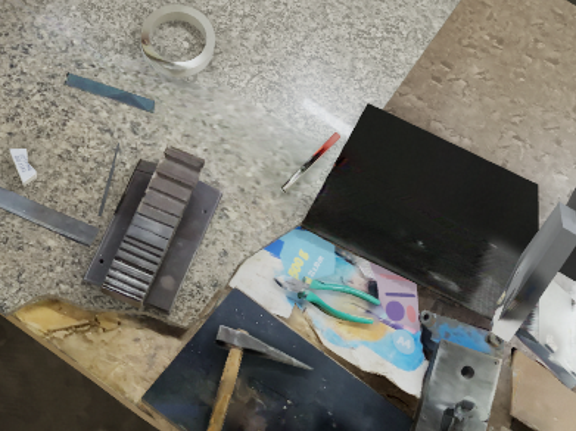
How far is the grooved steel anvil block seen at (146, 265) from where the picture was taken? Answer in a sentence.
The estimated depth of the grooved steel anvil block seen at (146, 265) from the camera is 1.45 metres.
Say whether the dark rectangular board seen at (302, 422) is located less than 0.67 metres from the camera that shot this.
no
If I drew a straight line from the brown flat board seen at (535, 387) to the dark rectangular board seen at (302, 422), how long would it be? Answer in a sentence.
Measured point to point, the brown flat board seen at (535, 387) and the dark rectangular board seen at (302, 422) are 0.33 metres apart.
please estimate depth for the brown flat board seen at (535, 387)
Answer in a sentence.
From the viewpoint of this photo, the brown flat board seen at (535, 387) is 1.54 metres away.
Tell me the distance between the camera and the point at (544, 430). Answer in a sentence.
From where the picture was taken, the point at (544, 430) is about 1.52 metres away.
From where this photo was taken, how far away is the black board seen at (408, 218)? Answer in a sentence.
The estimated depth of the black board seen at (408, 218) from the camera is 1.60 metres.
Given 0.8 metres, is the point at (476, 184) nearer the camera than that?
no
